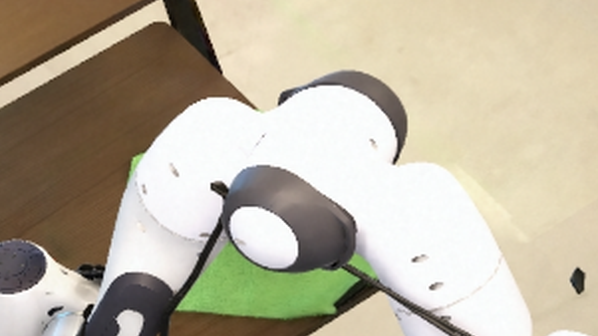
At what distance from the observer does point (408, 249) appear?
3.13 metres

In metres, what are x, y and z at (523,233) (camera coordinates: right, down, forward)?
(0.308, 0.090, 4.915)

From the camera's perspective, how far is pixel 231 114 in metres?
3.21

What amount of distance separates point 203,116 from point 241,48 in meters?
1.89

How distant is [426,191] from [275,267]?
0.488ft

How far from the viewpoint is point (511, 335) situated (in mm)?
3186

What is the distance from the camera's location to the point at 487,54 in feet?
16.80

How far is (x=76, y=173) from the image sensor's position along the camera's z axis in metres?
4.00

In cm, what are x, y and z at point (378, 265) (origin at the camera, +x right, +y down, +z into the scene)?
(7.0, 8.6, 316.2)

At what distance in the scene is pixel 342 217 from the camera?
10.222 ft

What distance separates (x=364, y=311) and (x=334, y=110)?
164.9cm

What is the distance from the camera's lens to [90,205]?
397.2 centimetres

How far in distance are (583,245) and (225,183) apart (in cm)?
176.8

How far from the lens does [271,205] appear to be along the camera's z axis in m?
3.22

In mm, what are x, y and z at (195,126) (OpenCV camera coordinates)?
(-93, -37, 3204)

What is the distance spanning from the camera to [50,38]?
3953 mm
